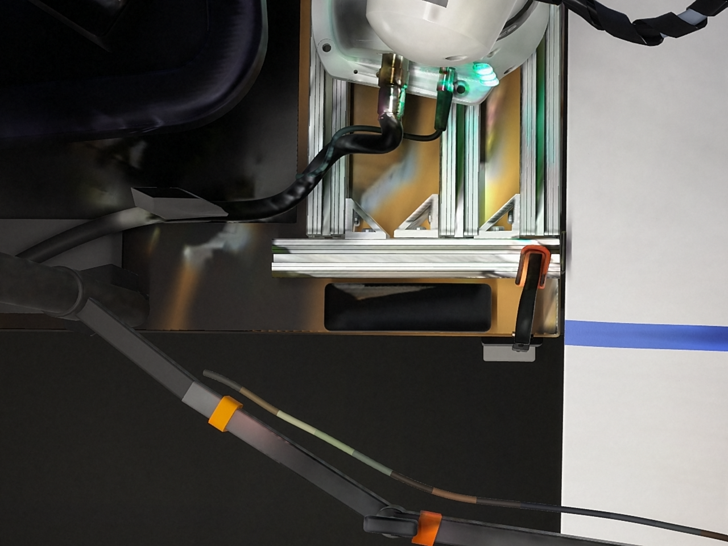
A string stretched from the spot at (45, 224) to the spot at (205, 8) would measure 0.32m.
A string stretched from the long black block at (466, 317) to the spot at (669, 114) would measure 0.28m.
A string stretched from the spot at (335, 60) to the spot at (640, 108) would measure 0.30m.
